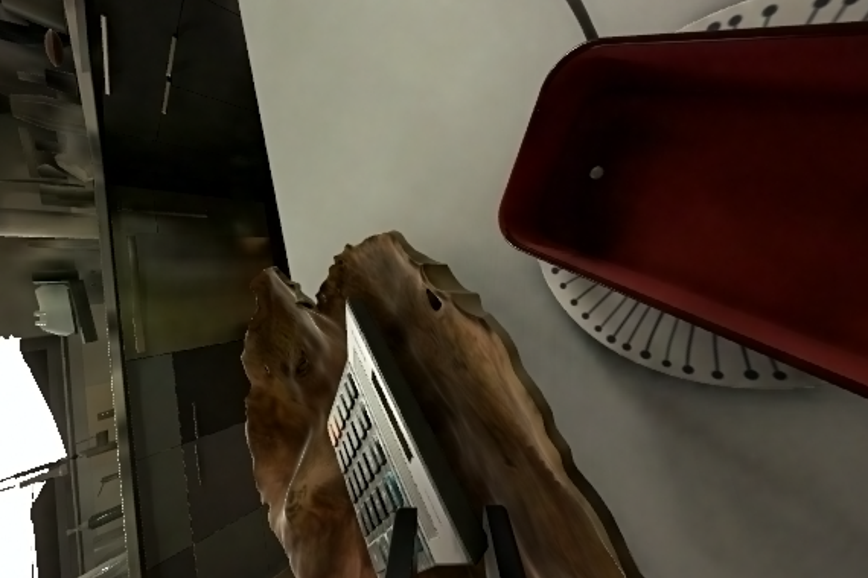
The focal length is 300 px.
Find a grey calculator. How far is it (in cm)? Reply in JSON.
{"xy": [372, 450], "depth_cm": 15.3}
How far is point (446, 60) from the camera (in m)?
0.155
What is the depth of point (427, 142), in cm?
16.8
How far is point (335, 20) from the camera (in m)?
0.222
